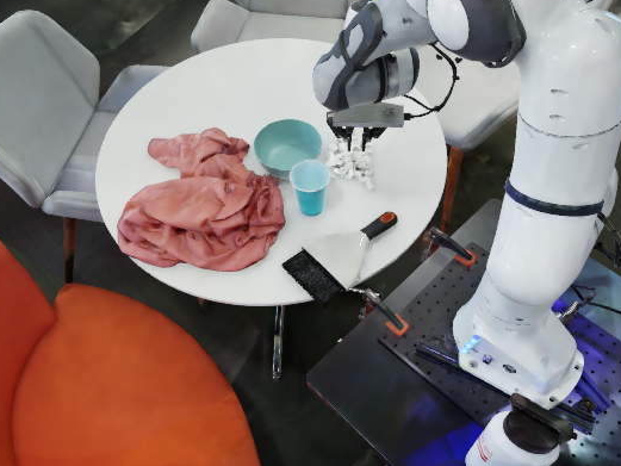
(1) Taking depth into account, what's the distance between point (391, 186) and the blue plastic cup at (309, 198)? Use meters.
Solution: 0.24 metres.
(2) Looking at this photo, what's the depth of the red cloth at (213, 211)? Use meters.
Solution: 1.31 metres.
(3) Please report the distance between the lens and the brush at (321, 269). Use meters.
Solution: 1.29 metres.
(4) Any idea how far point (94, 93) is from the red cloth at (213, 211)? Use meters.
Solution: 0.98 metres.
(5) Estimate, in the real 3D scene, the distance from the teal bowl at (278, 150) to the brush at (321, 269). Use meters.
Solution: 0.38 metres.
